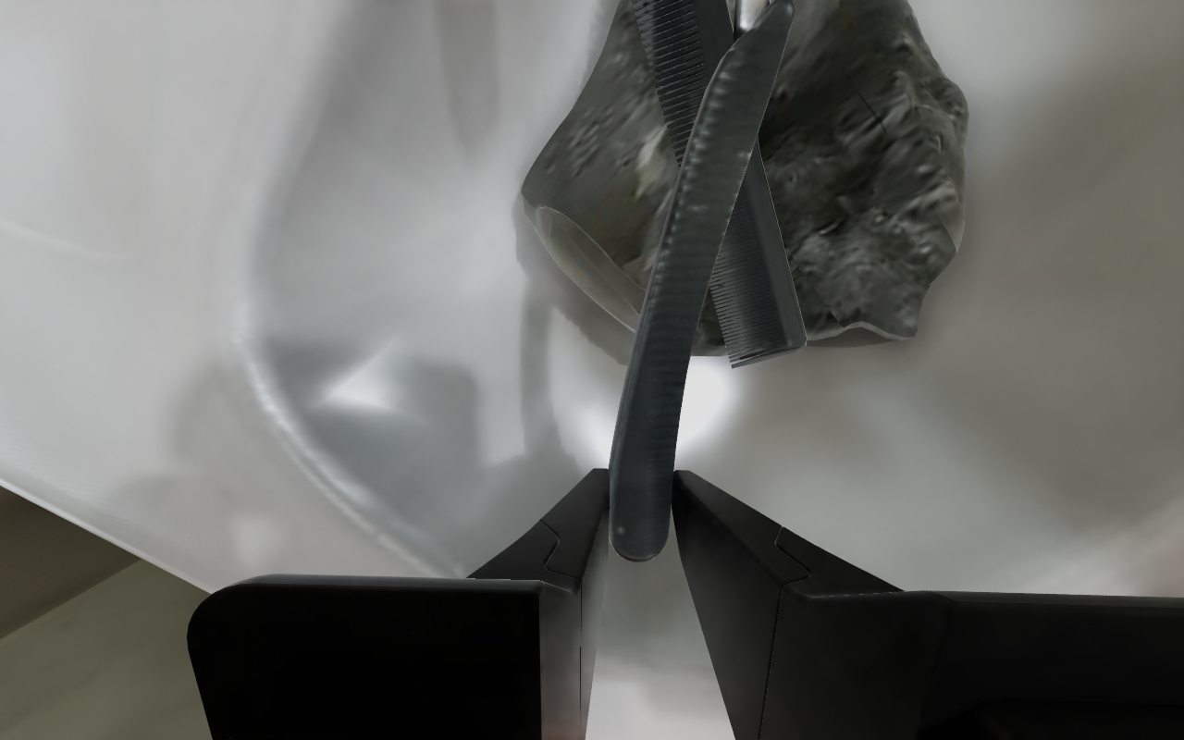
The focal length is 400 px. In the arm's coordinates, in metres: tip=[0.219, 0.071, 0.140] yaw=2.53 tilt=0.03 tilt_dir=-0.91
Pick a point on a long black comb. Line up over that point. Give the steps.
Long black comb: pixel (771, 329)
Where the gripper would land: (623, 389)
Error right in the picture ≈ 0.059 m
Error up in the picture ≈ 0.035 m
Picture right, in the arm's axes = (cos(yaw), sin(yaw)) = (cos(2.53), sin(2.53)) = (-0.819, 0.574)
Picture up, in the arm's axes = (-sin(yaw), cos(yaw)) = (-0.574, -0.819)
Move = error right × picture right + error up × picture up = 0.059 × (-0.819, 0.574) + 0.035 × (-0.574, -0.819) = (-0.068, 0.005) m
Goal = tip + move = (0.219, 0.071) + (-0.068, 0.005) = (0.151, 0.076) m
Length of the move = √((-0.068)² + 0.005²) = 0.068 m
Lined up before the move (within 0.02 m)? 0.068 ≥ 0.02, so no
